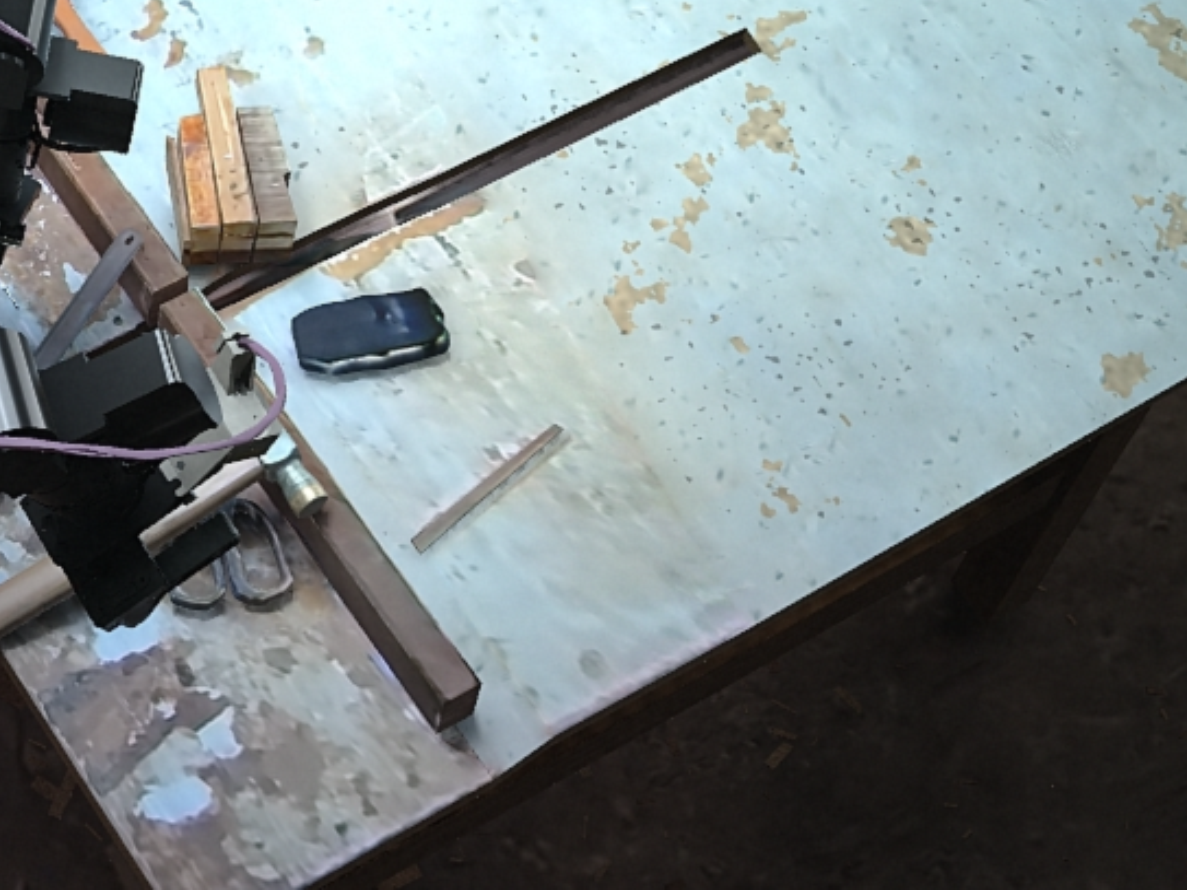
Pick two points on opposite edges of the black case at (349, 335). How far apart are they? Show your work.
Actual size ≈ 11.7 cm
Edges: (295, 344), (443, 322)
Size in the image = sqrt((443 - 295)^2 + (344 - 322)^2) = 150 px
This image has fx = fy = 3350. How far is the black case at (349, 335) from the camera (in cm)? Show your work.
Depth = focal length * actual size / size in the image = 3350 * 11.7 / 150 = 261.3 cm
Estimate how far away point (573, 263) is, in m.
2.642
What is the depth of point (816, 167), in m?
2.724
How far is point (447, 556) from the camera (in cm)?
248.4
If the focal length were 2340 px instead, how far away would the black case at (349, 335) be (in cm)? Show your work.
Depth = focal length * actual size / size in the image = 2340 * 11.7 / 150 = 182.5 cm
